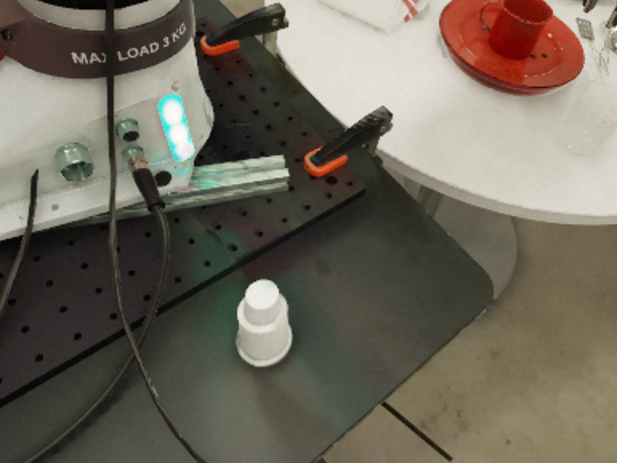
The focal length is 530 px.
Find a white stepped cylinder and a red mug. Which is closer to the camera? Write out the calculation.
White stepped cylinder: pixel (270, 324), depth ~ 37.4 cm
Red mug: pixel (518, 8), depth ~ 92.0 cm
Depths: 37.4 < 92.0
Closer to the camera: white stepped cylinder
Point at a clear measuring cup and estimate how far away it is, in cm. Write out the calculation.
Pixel: (600, 98)
Edge pixels: (561, 142), (613, 86)
Apparent size = sqrt((613 - 561)**2 + (142 - 86)**2) = 76 px
Real size ~ 11.1 cm
Depth = focal length * real size / apparent size = 530 * 11.1 / 76 = 77.4 cm
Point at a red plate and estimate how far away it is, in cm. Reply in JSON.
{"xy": [566, 48], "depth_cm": 93.8}
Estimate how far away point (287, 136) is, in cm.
54.3
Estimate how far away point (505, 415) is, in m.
1.26
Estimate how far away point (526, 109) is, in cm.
85.2
